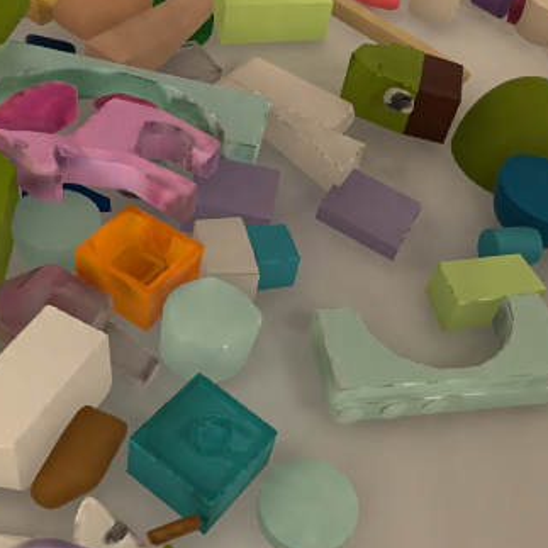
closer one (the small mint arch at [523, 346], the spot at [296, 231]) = The small mint arch at [523, 346]
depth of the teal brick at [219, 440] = 4 inches
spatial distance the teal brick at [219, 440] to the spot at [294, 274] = 2 inches
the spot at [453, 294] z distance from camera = 6 inches
